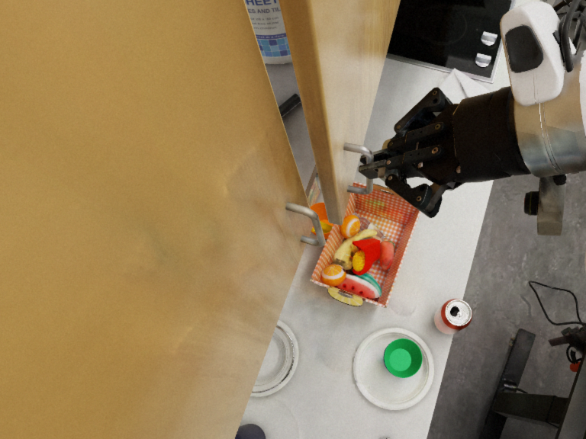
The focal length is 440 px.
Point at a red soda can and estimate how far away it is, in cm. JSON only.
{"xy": [459, 313], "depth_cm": 91.1}
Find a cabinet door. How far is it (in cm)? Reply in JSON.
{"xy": [336, 33], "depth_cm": 31.2}
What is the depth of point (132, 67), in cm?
17.3
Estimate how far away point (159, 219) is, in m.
0.222
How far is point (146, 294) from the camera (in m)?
0.230
